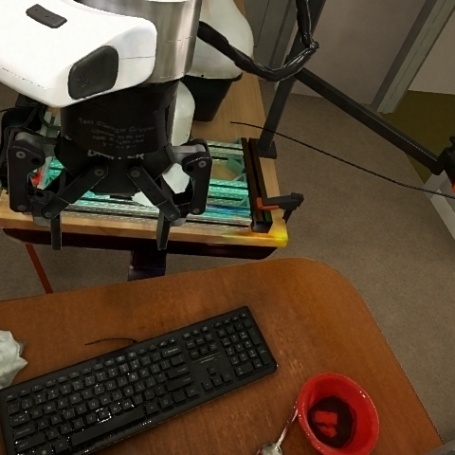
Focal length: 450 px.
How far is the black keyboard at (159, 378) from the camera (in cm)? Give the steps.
Real span ≈ 45.0 cm
Edge pixels: (2, 436), (265, 340)
Span in the image = √((265 − 2)² + (436 − 340)²) = 280 px
Depth = focal length × real span / span in the image = 450 × 45.0 / 280 = 72.3 cm
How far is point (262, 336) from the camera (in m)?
0.874
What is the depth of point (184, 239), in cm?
97.4
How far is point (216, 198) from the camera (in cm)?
102.2
